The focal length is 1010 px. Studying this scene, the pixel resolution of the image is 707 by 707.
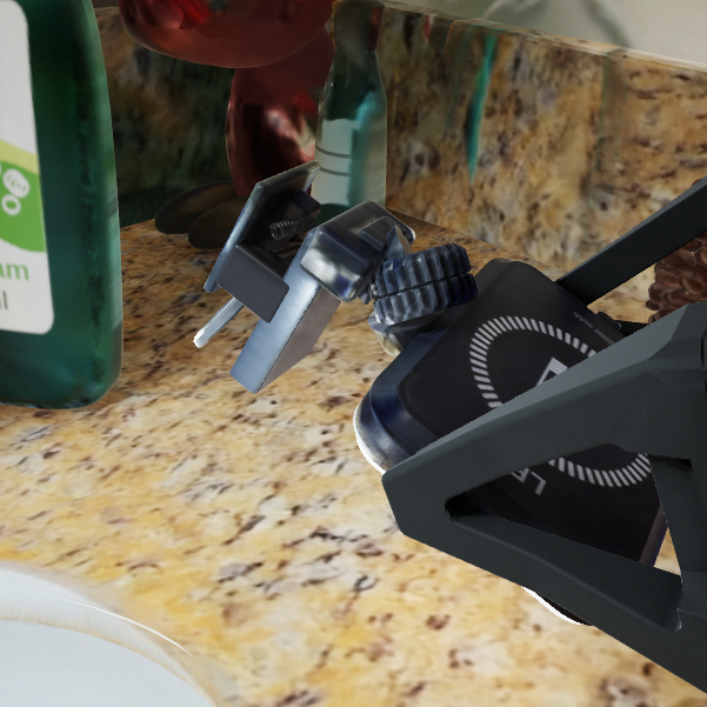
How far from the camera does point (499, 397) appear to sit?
0.222 metres

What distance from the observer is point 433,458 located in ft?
0.633

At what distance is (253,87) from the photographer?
457mm

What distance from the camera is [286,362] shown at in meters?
0.259

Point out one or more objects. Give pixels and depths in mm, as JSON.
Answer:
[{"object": "black magnetic charger", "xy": [497, 320], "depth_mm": 242}]

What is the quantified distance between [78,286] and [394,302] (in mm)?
126

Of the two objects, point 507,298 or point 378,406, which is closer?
point 378,406

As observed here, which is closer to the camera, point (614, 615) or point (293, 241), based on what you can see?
point (614, 615)

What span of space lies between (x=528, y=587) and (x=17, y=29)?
19.9 centimetres

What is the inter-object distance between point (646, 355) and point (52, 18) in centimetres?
19.9

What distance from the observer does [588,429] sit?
162mm

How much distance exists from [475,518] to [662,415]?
59mm

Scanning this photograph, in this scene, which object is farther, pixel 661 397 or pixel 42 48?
pixel 42 48

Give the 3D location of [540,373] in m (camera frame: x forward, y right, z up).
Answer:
(0.235, 0.044, -0.005)

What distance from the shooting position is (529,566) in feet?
0.624

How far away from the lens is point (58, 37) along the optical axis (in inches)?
10.90

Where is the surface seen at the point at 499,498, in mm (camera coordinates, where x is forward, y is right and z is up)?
(200, 29, -29)

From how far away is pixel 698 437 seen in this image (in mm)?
147
